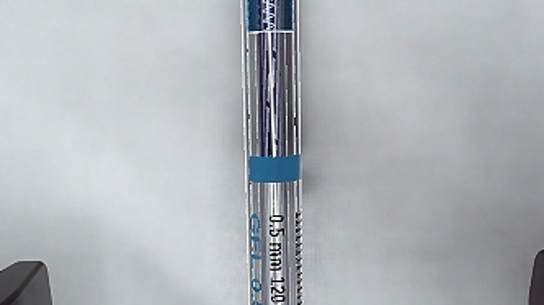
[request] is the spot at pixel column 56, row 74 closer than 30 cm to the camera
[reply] yep
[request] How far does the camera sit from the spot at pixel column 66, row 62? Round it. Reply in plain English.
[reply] Somewhere near 14 cm.
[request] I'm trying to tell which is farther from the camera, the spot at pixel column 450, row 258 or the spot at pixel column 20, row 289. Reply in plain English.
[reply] The spot at pixel column 450, row 258, it's more distant.
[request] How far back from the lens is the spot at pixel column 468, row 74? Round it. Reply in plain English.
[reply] 14 cm or so.
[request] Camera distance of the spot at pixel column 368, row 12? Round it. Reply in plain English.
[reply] Its depth is about 14 cm.
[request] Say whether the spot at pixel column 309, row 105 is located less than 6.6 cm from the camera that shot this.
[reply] nope
